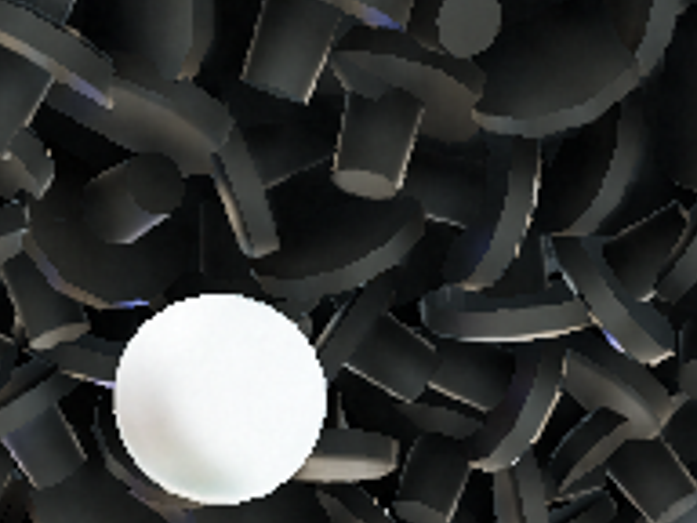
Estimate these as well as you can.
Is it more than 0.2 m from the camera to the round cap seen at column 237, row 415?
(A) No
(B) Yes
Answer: A
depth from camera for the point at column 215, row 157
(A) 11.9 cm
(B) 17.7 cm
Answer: A
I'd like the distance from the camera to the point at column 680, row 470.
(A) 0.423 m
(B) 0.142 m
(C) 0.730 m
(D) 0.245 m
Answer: B
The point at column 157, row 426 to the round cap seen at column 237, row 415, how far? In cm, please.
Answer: 0.6 cm.
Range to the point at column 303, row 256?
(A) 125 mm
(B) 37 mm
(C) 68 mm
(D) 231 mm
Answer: A
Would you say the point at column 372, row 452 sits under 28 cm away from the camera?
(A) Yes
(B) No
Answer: A
